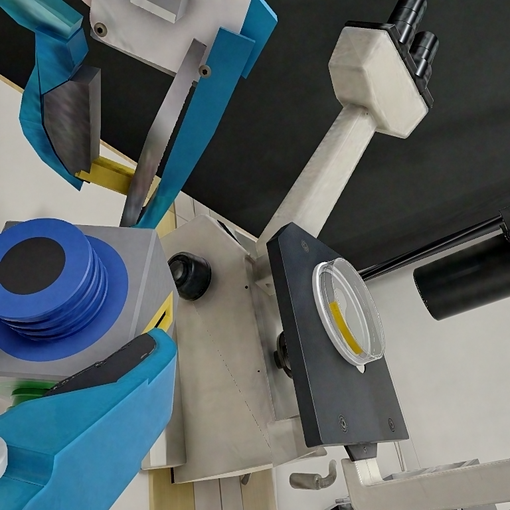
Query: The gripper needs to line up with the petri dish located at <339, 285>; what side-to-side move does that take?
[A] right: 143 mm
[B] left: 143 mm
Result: A
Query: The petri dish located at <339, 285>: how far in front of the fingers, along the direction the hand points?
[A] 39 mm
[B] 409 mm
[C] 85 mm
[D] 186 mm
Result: D
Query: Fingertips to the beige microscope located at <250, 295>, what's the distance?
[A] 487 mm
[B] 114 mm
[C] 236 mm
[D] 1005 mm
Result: C
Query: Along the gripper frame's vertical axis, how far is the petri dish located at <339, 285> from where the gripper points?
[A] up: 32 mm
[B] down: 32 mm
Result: B
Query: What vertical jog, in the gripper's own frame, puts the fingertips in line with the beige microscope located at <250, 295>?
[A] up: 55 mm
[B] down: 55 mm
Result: B
